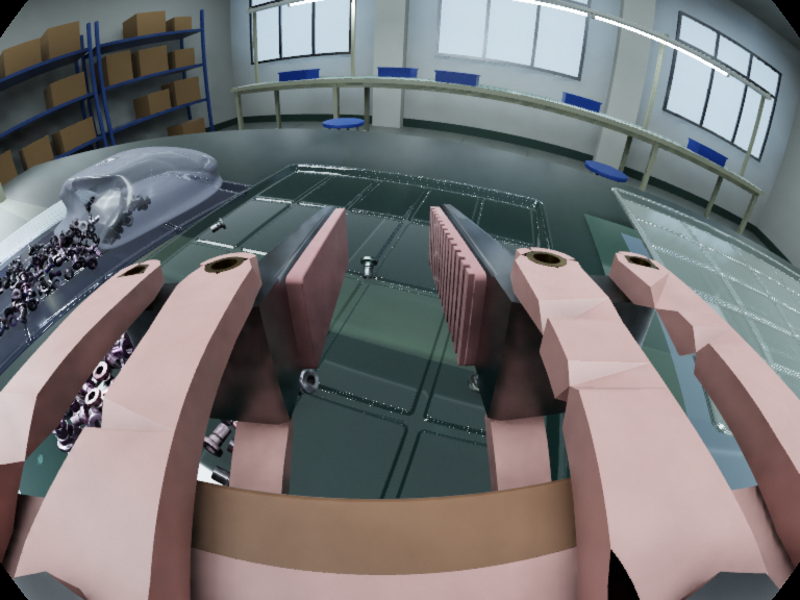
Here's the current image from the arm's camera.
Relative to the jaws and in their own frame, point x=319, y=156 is 0.082 metres left, 0.016 metres up and 0.289 metres forward.
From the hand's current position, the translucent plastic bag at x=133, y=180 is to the left.
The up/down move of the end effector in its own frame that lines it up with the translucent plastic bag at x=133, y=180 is 0.027 metres up.
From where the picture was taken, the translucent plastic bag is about 0.181 metres away.
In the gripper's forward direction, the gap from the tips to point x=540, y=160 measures 0.334 metres.
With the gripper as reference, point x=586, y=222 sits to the right.
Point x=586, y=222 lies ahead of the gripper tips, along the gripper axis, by 0.149 metres.
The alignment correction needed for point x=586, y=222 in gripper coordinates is 0.174 metres right and 0.026 metres down.
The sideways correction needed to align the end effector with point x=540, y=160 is 0.207 metres right.
